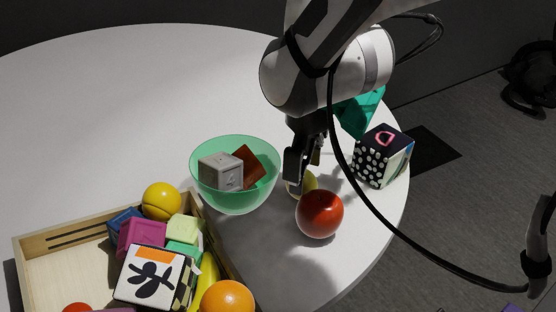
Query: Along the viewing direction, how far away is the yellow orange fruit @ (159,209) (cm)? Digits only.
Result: 87.3
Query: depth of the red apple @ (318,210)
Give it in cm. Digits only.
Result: 89.1
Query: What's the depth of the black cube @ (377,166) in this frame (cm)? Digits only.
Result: 100.8
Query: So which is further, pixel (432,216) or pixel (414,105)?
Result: pixel (414,105)
